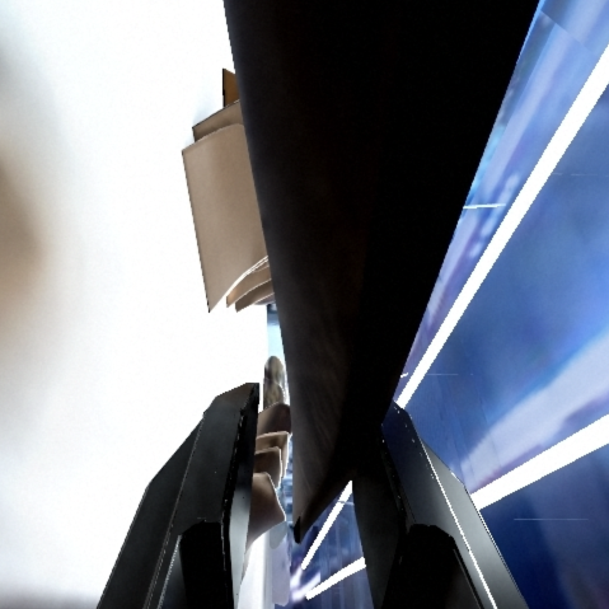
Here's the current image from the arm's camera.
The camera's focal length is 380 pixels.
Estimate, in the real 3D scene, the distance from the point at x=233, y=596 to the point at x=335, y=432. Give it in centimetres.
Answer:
About 3 cm apart.
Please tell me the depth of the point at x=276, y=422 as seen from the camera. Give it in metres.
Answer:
Estimated at 1.25 m.
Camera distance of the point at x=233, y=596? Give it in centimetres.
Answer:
Approximately 6 cm.
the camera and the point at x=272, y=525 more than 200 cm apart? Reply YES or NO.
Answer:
NO.
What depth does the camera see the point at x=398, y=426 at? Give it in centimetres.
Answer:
It's about 7 cm away.
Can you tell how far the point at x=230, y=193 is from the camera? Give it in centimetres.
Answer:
Close to 80 cm.
